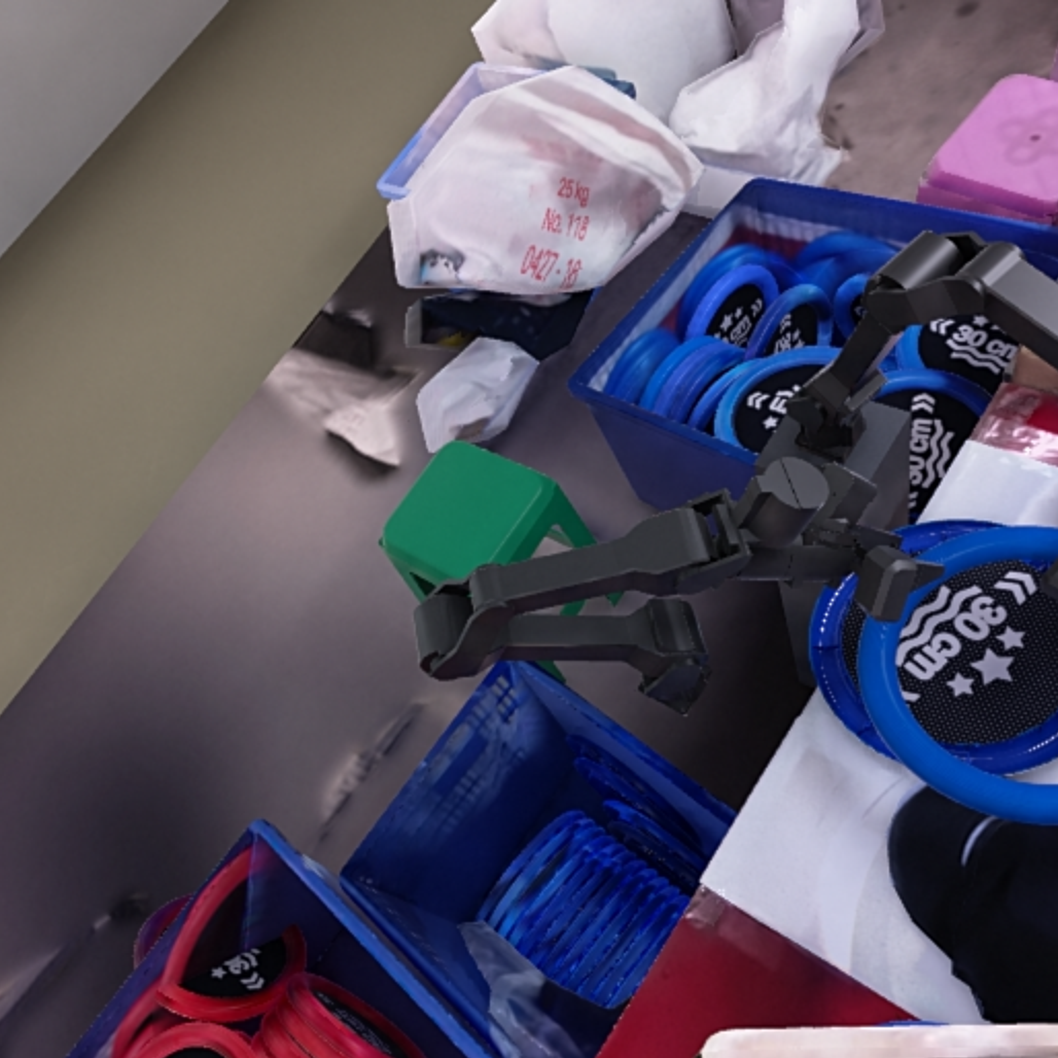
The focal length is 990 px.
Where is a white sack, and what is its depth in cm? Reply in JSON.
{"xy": [571, 167], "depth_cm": 208.6}
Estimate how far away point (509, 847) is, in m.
1.91
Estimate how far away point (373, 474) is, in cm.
253.3
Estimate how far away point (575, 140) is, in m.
2.10
